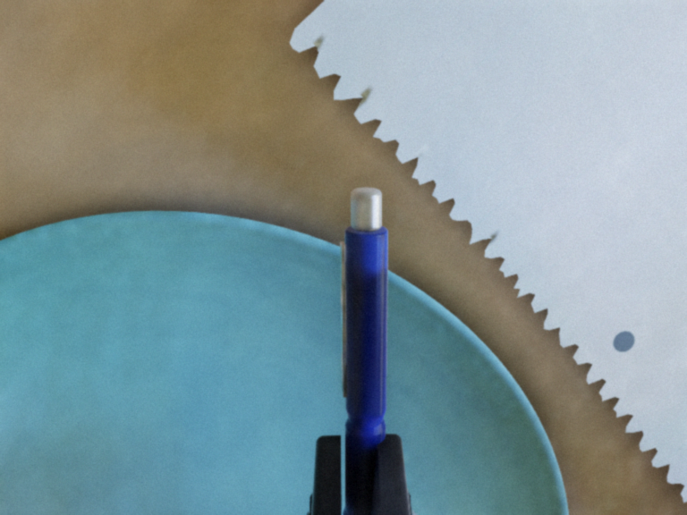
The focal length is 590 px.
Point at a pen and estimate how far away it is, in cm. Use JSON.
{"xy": [368, 376], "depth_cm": 13.9}
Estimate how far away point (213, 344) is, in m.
0.202
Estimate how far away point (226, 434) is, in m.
0.214
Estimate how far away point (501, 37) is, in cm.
14.7
